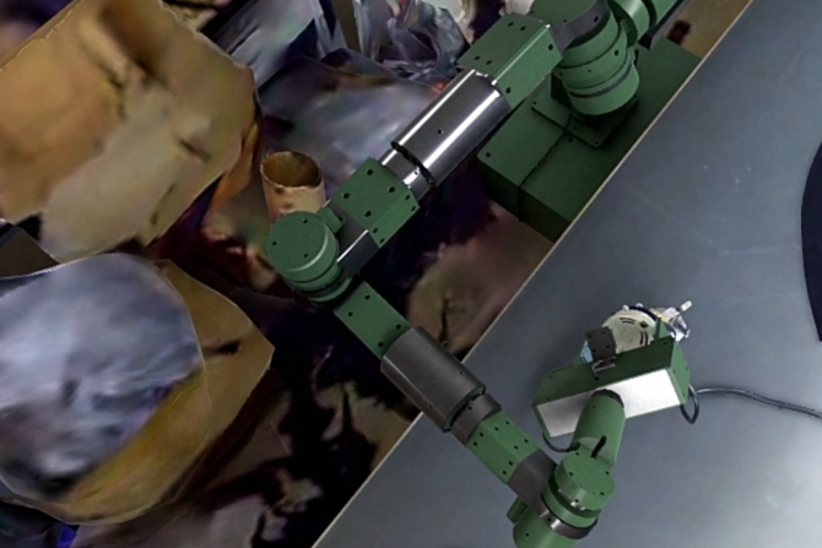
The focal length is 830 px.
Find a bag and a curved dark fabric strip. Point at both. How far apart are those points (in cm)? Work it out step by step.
Bag: at (93, 388), depth ≈ 140.2 cm
Curved dark fabric strip: at (821, 205), depth ≈ 123.6 cm
Difference in the image plane ≈ 119.4 cm
Depth difference = 140.2 − 123.6 = 16.6 cm
Straight-line distance = √(difference in the image plane² + depth difference²) = √(119.4² + 16.6²) = 120.5 cm
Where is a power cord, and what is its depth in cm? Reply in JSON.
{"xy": [784, 405], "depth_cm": 112.2}
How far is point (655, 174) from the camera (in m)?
1.28
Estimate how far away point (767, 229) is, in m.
1.23
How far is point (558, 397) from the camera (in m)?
0.86
